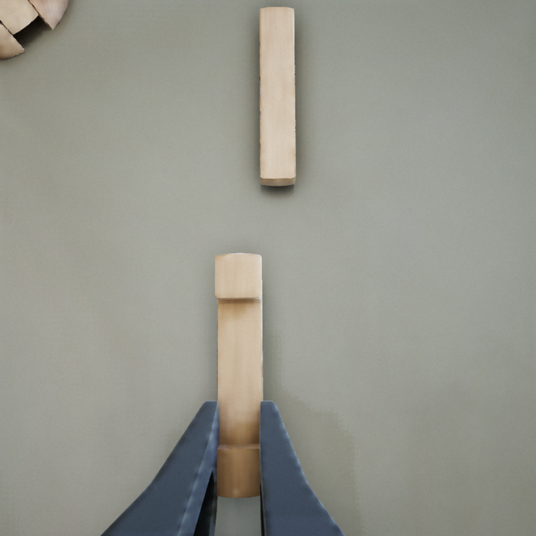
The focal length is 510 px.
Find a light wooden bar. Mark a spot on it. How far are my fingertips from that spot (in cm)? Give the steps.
Where the fingertips would meet: at (240, 418), depth ≈ 12.3 cm
Light wooden bar: at (283, 149), depth ≈ 16.0 cm
Forward = object depth - fingertip depth = 16.0 - 12.3 = 3.7 cm
Right of the fingertips ≈ 1.1 cm
Down from the fingertips ≈ -7.4 cm
Straight-line distance = sqrt(forward^2 + right^2 + down^2) = sqrt(3.7^2 + 1.1^2 + (-7.4)^2) = 8.3 cm
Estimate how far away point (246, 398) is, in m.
0.124
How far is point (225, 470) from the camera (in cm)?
11.7
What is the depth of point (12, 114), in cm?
17.4
